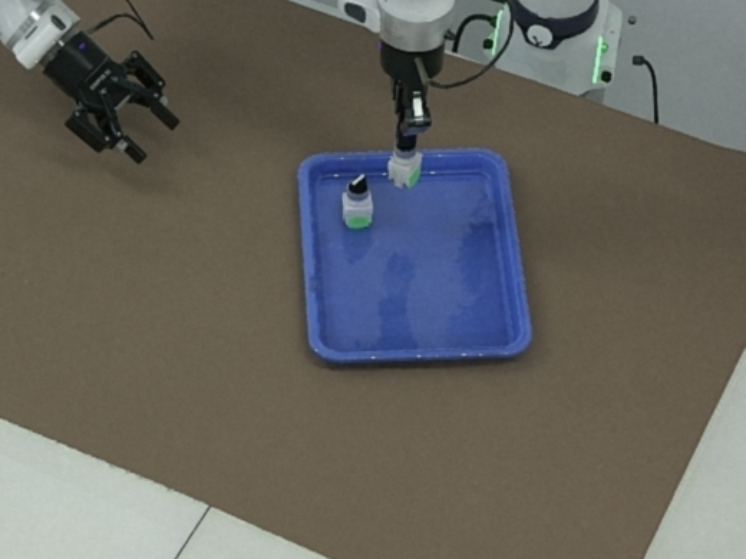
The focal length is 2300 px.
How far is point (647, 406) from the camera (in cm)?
267.4
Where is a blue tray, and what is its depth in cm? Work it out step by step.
Pixel: (378, 308)
Endpoints: (302, 259), (519, 251)
Apparent size = sqrt((519 - 302)**2 + (259 - 251)**2) = 217 px
Real size ~ 26.3 cm
Distance = focal length * real size / apparent size = 2300 * 26.3 / 217 = 278.8 cm
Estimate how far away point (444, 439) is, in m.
2.643
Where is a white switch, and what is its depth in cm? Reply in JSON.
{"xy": [400, 164], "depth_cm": 276.8}
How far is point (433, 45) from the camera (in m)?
2.592
